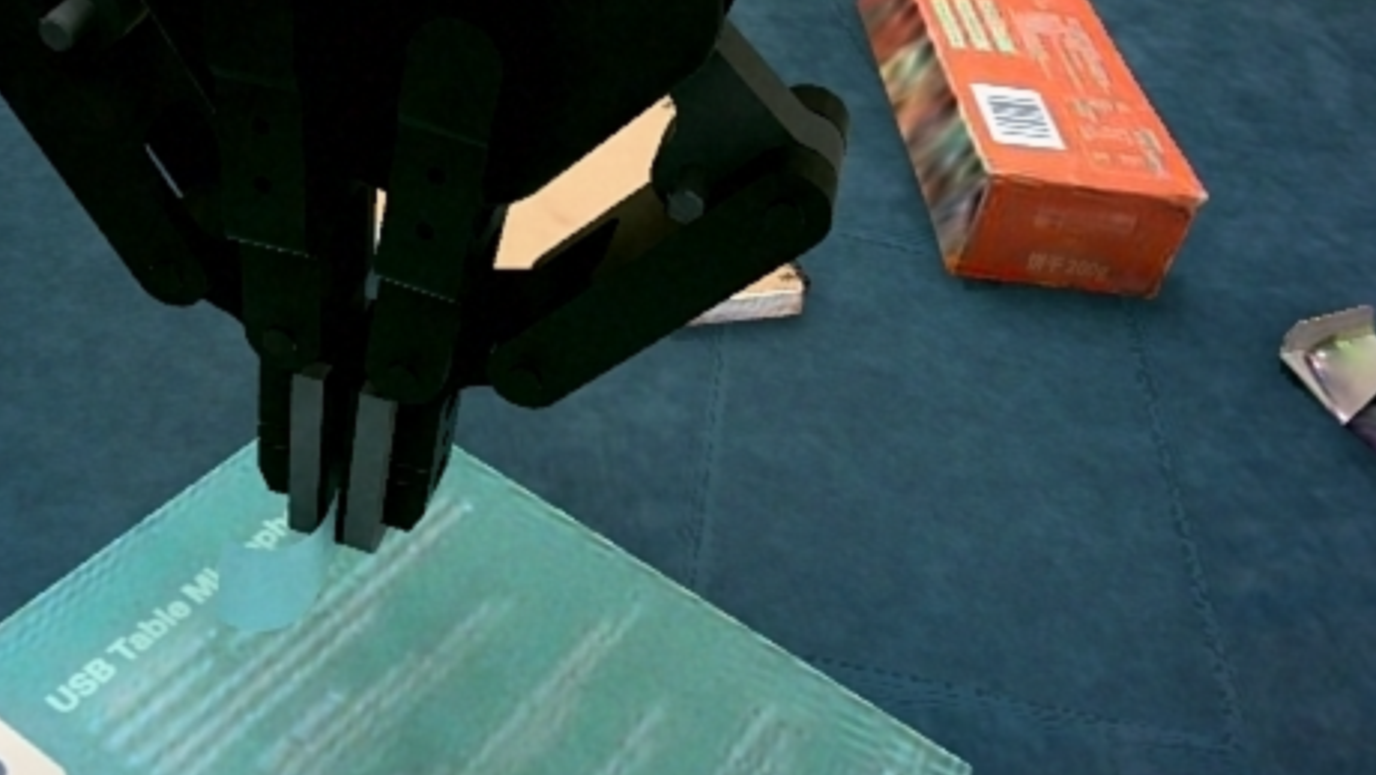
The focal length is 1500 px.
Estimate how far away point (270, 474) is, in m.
0.248
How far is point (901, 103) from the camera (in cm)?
67.8
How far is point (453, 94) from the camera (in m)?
0.181
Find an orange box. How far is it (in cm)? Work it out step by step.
Pixel: (1021, 91)
Edges: (906, 146), (1127, 70)
Span in the image = sqrt((1127 - 906)**2 + (146 - 70)**2) = 234 px
True span ~ 9.9 cm
Depth = focal length * true span / span in the image = 1500 * 9.9 / 234 = 63.5 cm
